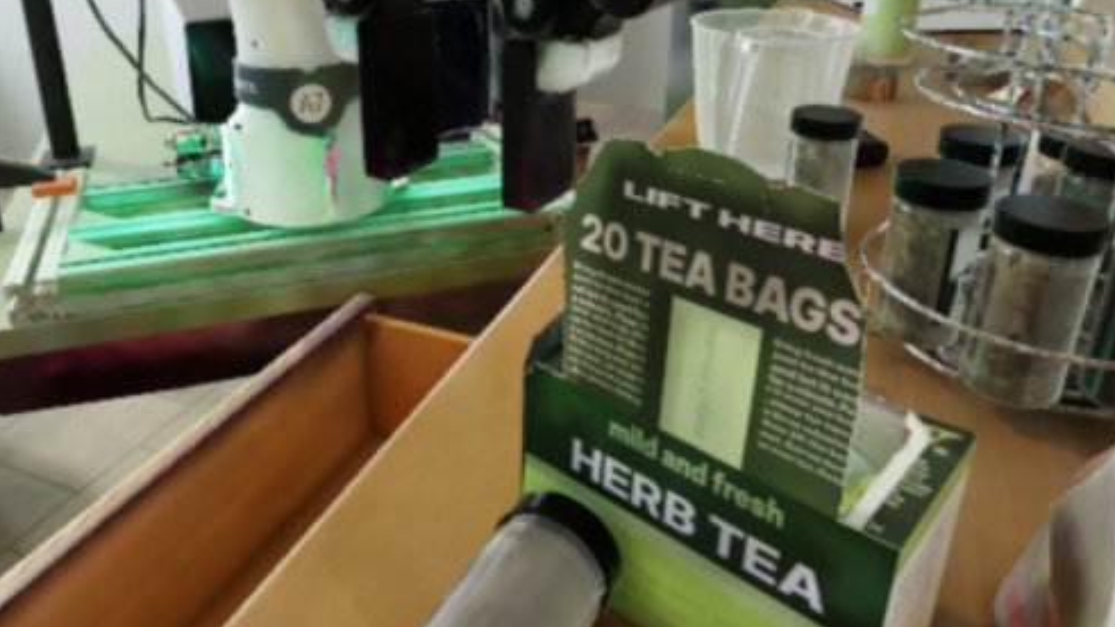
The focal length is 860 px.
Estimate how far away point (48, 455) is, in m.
1.75
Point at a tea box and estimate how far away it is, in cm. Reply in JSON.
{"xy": [680, 325], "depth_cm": 25.5}
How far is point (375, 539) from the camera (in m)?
0.34
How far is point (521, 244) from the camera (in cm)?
82.4
